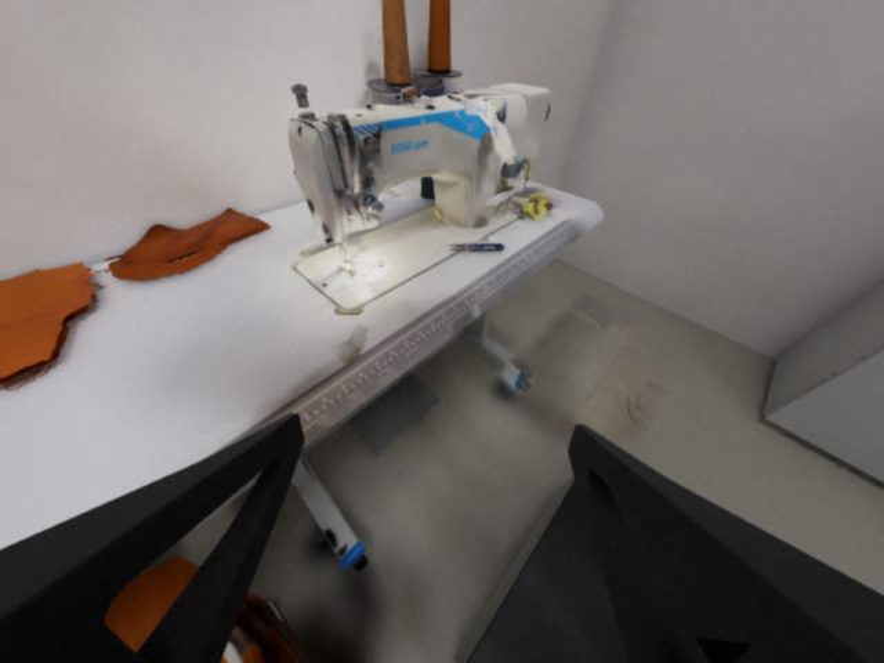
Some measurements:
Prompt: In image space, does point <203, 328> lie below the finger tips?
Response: no

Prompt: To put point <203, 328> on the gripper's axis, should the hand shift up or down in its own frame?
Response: down

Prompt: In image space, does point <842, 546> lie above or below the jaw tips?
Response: below

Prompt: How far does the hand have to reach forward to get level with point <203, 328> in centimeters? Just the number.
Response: 28.3

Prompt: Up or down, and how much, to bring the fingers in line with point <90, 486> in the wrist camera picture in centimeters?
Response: down by 16.8

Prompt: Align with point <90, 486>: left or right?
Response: left

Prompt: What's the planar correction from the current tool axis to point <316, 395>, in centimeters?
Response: left by 14.8, down by 14.0

